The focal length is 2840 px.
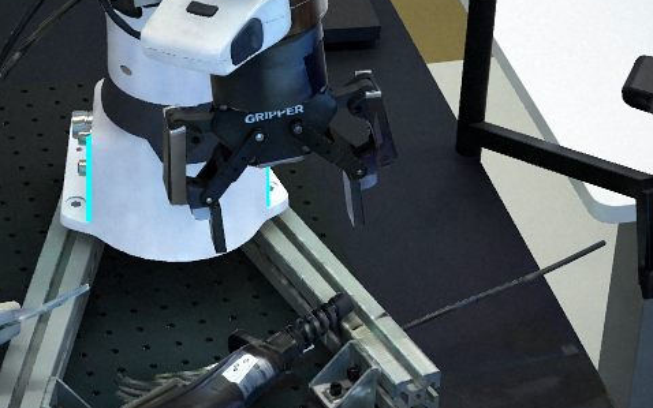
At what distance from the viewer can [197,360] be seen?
2242mm

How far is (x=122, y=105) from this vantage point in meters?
2.220

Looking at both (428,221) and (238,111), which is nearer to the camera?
(238,111)

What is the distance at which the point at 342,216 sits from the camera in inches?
96.20

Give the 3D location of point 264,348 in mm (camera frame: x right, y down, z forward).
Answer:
(-47, 110, 2167)

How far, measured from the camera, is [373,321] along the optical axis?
2230 millimetres

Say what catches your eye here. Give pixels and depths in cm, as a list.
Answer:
- black handheld switch (235, 385): 213.6 cm

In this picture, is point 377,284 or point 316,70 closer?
point 316,70

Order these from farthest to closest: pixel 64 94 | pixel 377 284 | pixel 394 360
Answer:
pixel 64 94
pixel 377 284
pixel 394 360

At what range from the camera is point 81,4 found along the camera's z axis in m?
2.723

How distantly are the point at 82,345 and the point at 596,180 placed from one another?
43.9 cm

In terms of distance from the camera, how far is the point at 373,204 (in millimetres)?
2462

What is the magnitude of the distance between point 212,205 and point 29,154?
64.4 cm

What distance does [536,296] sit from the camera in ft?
7.738

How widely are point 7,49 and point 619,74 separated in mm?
1038

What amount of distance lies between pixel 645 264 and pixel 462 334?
0.526ft

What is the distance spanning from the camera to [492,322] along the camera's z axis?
2.325 metres

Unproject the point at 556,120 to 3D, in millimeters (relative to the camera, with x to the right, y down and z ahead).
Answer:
(212, -77, 2617)
